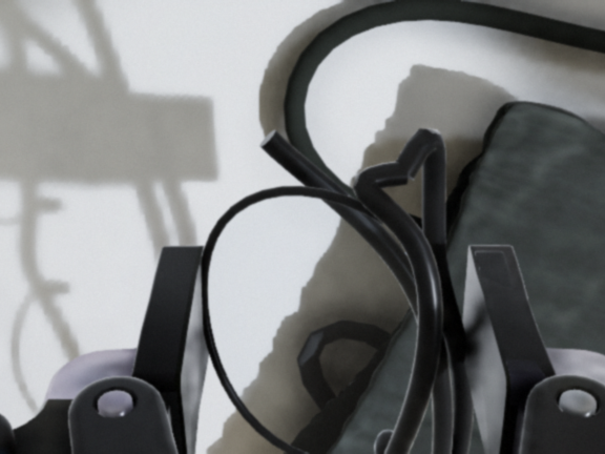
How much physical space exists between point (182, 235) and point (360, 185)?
0.11m

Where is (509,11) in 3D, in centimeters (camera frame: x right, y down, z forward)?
(4.4, -4.6, 19.3)

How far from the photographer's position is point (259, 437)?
0.26 metres

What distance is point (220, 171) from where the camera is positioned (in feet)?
0.72

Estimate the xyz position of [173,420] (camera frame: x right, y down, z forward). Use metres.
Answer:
(-0.018, 0.027, 0.127)

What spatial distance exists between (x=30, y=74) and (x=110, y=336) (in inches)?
2.89

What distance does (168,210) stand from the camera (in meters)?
0.22

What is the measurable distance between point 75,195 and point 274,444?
0.09 metres

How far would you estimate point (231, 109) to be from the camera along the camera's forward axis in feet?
0.69

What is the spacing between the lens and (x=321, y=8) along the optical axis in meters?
0.20

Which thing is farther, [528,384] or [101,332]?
[101,332]

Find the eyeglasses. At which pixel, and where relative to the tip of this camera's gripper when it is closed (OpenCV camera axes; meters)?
(346, 362), offset (0.001, 0.011, -0.017)

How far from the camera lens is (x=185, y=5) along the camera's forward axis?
0.656ft

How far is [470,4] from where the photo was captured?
193 millimetres

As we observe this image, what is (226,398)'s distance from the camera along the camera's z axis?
0.825 feet

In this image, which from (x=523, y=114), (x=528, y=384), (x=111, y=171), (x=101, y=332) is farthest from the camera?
(x=101, y=332)

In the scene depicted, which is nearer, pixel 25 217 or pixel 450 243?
pixel 450 243

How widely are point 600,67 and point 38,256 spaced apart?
0.14m
